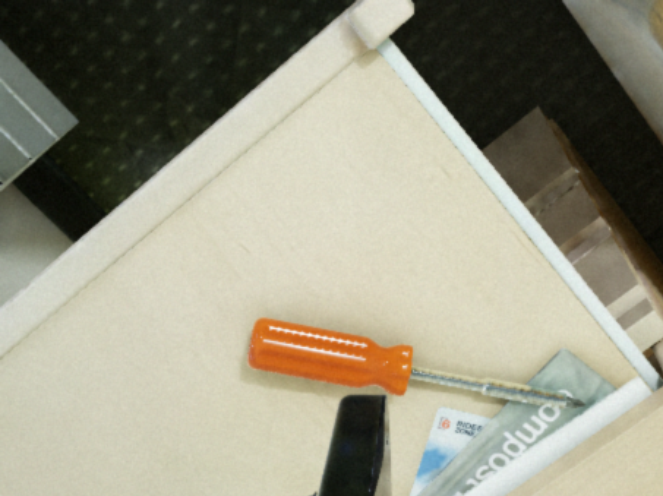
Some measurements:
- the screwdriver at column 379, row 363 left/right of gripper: left
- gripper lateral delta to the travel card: left: 4cm
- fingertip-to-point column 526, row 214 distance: 39cm
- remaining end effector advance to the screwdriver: 36cm
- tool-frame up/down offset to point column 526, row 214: down: 7cm
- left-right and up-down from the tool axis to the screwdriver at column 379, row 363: left: 8cm, down: 15cm
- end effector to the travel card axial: 38cm
